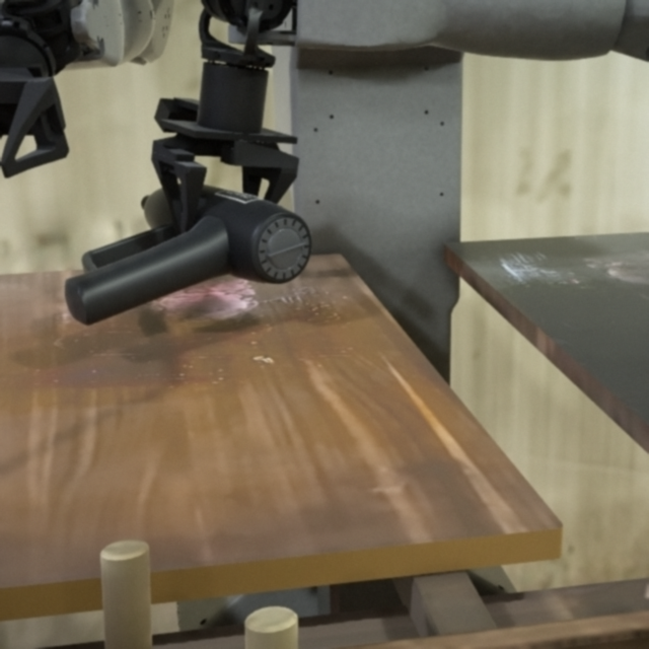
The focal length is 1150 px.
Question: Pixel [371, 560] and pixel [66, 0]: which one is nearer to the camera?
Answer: pixel [371, 560]

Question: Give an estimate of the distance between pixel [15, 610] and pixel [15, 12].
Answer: ~60.0 centimeters

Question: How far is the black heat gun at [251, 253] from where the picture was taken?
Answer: ~92.9 centimeters

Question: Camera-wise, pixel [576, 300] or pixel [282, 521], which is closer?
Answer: pixel [282, 521]

